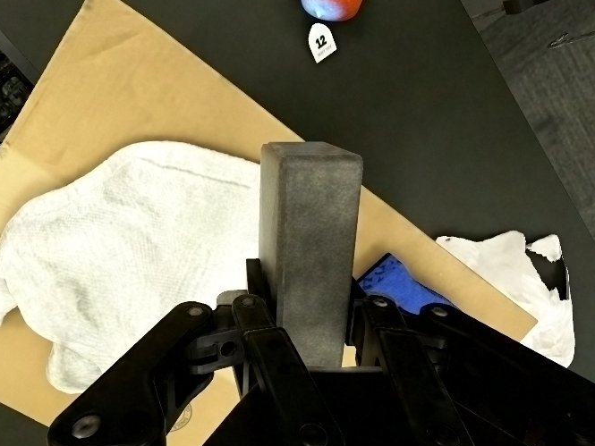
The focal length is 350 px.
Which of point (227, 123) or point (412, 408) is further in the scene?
point (227, 123)

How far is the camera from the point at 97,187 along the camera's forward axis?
0.239 metres

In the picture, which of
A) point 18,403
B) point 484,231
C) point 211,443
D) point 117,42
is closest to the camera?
point 211,443

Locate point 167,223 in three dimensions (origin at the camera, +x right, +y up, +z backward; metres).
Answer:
(-0.100, 0.000, -0.255)

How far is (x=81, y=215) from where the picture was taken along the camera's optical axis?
23.2 cm

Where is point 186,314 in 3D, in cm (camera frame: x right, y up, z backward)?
(-3.7, -3.0, -11.2)

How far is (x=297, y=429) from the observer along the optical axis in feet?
0.236

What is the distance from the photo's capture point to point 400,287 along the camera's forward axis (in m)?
0.301

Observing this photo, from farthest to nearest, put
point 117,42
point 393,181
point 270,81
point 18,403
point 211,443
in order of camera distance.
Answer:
1. point 393,181
2. point 270,81
3. point 18,403
4. point 117,42
5. point 211,443

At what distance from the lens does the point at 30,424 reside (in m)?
0.592

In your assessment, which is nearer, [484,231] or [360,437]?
[360,437]

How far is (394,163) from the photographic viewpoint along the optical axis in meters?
0.572

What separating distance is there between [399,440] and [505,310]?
32.0cm

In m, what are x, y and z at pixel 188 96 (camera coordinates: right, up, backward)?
(-0.084, 0.096, -0.251)

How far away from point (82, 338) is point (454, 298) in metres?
0.312

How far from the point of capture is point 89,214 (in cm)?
23.3

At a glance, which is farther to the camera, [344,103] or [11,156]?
[344,103]

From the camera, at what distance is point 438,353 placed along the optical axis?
0.129m

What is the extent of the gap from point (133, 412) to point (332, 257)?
80mm

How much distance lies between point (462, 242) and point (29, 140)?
23.55 inches

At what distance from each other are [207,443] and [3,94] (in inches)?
23.28

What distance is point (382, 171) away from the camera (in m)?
0.573

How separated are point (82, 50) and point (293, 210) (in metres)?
0.221
